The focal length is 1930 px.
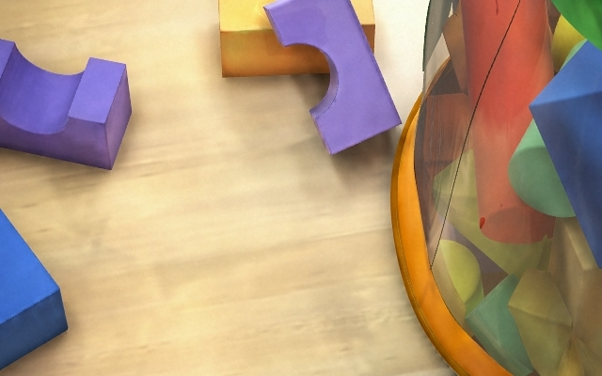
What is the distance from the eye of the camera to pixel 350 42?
0.911 m

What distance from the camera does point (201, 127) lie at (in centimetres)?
95.8

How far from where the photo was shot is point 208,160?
3.106ft

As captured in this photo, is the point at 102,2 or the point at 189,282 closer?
the point at 189,282

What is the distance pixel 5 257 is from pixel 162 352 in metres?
0.084

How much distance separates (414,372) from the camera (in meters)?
0.882

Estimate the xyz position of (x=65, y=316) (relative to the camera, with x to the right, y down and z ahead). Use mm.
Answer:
(-108, 59, 884)

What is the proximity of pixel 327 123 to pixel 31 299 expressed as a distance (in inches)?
6.47

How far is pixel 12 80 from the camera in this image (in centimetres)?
93.8

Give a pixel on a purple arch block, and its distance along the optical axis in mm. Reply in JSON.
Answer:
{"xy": [38, 126], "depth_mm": 935}

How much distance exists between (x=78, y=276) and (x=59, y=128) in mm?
73

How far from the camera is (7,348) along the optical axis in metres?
0.873

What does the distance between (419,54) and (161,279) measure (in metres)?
0.183

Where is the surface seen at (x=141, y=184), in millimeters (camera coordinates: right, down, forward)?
(-77, -2, 939)

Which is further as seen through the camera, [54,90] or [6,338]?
[54,90]

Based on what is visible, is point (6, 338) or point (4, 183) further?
point (4, 183)

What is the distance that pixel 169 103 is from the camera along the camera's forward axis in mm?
966

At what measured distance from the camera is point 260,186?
938 mm
